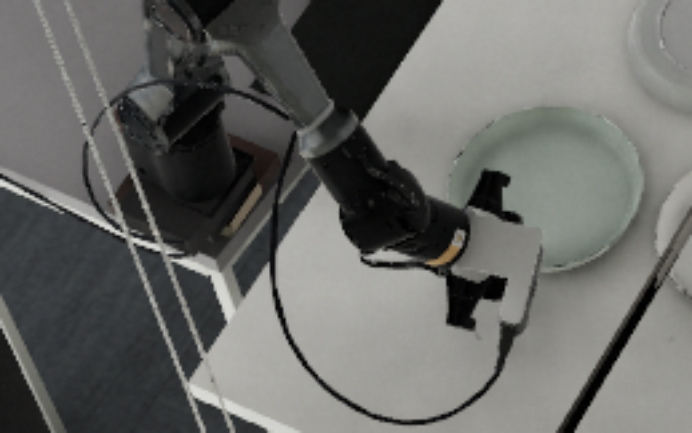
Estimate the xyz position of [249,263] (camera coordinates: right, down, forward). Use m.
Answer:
(-0.118, 0.058, 3.834)

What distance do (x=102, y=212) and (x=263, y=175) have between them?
16.5 centimetres

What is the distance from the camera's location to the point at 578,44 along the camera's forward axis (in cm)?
302.0

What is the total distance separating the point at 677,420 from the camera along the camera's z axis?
9.086 feet

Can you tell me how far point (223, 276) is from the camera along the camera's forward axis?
3055 millimetres

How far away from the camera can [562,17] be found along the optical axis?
3.041 metres

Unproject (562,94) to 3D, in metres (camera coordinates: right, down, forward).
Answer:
(0.209, -0.117, 2.989)

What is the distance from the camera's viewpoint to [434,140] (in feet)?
9.789

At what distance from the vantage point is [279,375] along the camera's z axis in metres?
2.865

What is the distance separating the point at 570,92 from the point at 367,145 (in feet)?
1.312

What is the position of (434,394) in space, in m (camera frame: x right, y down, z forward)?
(0.080, 0.162, 2.827)

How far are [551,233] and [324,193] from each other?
0.747 feet

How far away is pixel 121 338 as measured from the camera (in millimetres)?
3803

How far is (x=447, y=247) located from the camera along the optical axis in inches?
107.29

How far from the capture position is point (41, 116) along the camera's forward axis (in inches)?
123.15

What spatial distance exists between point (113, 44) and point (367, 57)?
266 mm
